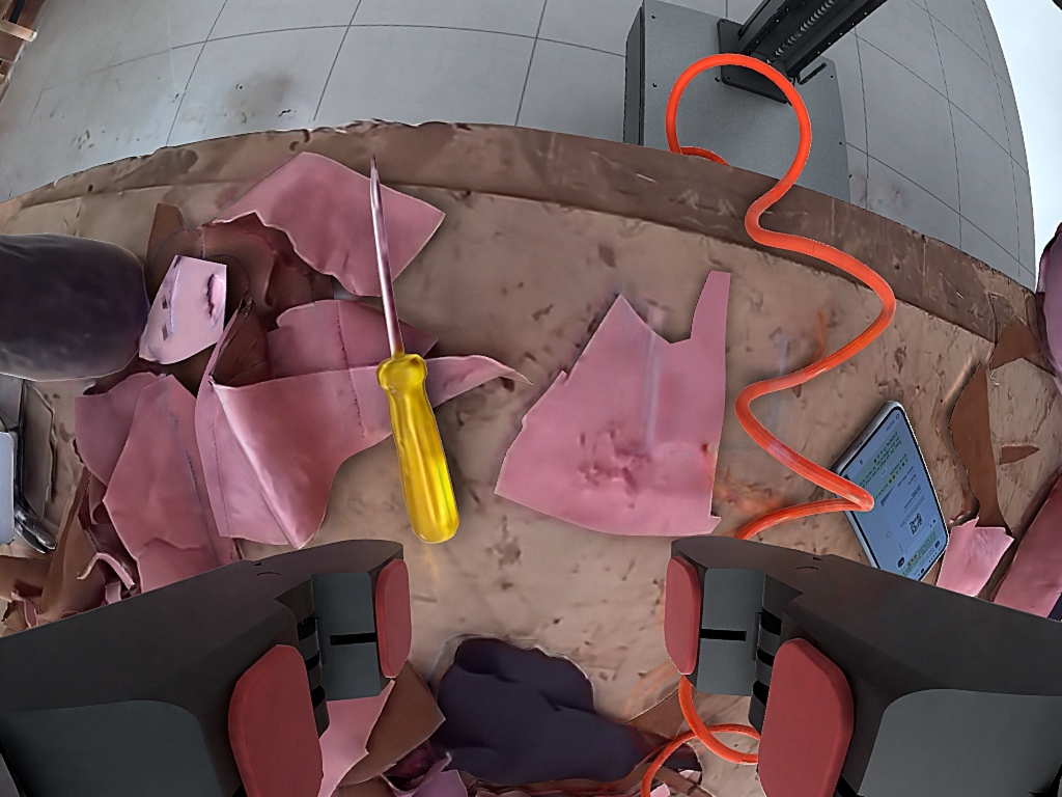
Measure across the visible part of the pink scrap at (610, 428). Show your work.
Real span: about 12.6 cm
Opposite edges: (607, 533), (615, 299)
Span in the image = sqrt((615 - 607)^2 + (533 - 299)^2) = 234 px
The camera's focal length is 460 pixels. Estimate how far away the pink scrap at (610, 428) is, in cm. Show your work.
Distance = focal length * real span / span in the image = 460 * 12.6 / 234 = 24.8 cm
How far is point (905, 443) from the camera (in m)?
0.243
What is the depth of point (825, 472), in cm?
17.5
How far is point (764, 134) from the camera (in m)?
0.775
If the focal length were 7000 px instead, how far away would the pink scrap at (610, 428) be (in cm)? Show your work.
Distance = focal length * real span / span in the image = 7000 * 12.6 / 234 = 376.9 cm
